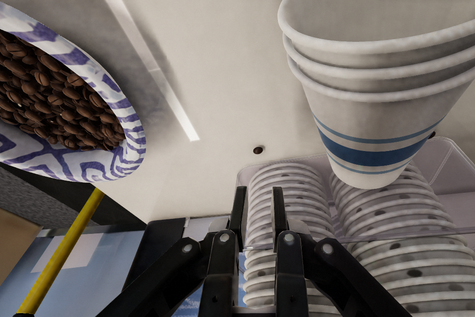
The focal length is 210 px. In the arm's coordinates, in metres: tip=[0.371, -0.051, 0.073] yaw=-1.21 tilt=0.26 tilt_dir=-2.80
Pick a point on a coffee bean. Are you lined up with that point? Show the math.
Coffee bean: at (4, 75)
Going straight down, the gripper lands at: (260, 130)
Offset right in the picture ~ -0.170 m
Offset up in the picture ~ 0.061 m
Picture right, in the arm's axes = (cos(yaw), sin(yaw)) = (cos(-1.21), sin(-1.21)) = (0.353, -0.936)
Picture up, in the arm's axes = (-sin(yaw), cos(yaw)) = (0.936, 0.353)
Move = offset right * picture right + offset up * picture up = -0.170 * (0.353, -0.936) + 0.061 * (0.936, 0.353) = (-0.003, 0.181) m
Goal = tip + move = (0.371, -0.051) + (-0.003, 0.181) = (0.368, 0.130) m
Length of the move = sqrt((-0.003)**2 + 0.181**2) = 0.181 m
Lined up (within 0.02 m)? 0.181 >= 0.02, so no
